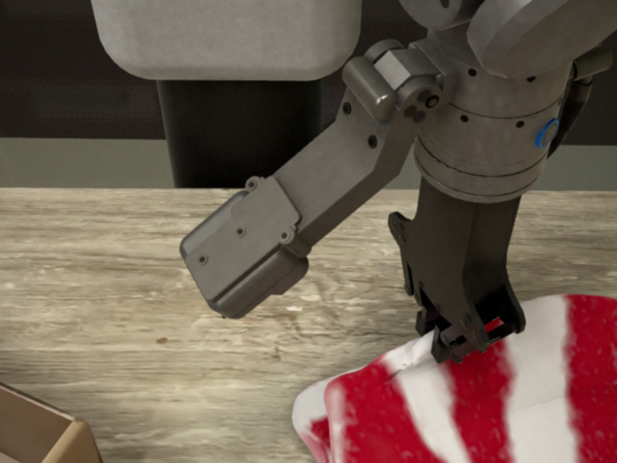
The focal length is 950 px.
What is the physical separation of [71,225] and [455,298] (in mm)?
339

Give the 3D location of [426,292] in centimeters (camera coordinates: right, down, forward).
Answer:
(6.1, 3.2, 48.7)

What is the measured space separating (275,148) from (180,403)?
8.66 inches

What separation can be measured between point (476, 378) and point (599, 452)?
0.09 metres

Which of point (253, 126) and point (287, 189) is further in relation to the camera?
point (253, 126)

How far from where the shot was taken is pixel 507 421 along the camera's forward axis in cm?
54.9

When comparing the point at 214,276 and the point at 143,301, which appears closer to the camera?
the point at 214,276

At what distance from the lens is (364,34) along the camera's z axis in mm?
2201

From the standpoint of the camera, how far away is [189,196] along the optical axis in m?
0.71

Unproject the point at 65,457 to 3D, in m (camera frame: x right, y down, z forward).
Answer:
(-0.118, 0.109, 0.458)

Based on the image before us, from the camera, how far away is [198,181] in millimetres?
756

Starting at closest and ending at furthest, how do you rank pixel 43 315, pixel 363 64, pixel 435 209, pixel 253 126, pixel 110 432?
pixel 363 64 → pixel 435 209 → pixel 110 432 → pixel 43 315 → pixel 253 126

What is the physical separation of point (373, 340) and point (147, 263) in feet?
0.56

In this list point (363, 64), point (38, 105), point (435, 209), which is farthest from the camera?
point (38, 105)

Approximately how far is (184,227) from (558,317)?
278 mm

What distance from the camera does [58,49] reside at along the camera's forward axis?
216.9 centimetres

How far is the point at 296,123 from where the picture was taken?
71.8 centimetres

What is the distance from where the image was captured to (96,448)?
0.49 metres

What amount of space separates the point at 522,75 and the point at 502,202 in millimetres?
102

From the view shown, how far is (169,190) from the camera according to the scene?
2.338 ft

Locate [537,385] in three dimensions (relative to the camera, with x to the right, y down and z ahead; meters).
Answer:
(0.134, 0.090, 0.554)

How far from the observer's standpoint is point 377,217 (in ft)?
2.28

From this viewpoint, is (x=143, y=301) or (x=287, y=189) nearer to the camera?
(x=287, y=189)
